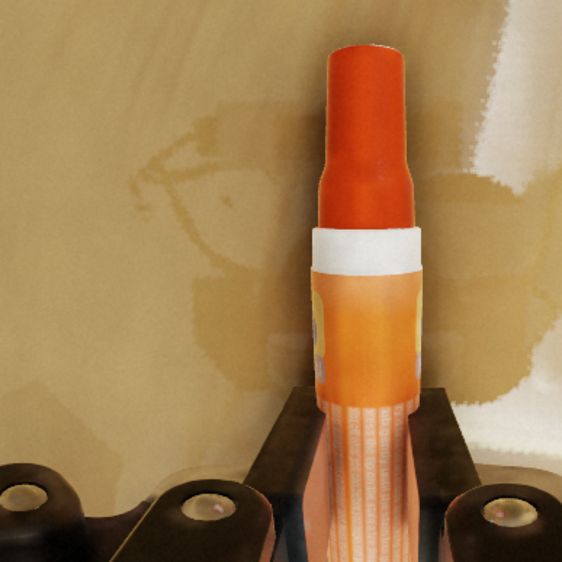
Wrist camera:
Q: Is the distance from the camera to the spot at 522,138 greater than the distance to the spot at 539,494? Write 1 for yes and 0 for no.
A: 1
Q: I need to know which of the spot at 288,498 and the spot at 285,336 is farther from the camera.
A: The spot at 285,336
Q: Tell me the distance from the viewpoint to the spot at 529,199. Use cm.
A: ~7.7 cm
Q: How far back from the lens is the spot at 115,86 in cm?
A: ~8.8 cm
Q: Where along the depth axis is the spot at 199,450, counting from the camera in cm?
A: ~9.6 cm
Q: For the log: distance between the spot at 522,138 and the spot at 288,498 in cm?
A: ~7.1 cm
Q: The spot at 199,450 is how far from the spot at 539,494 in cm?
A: ~7.2 cm
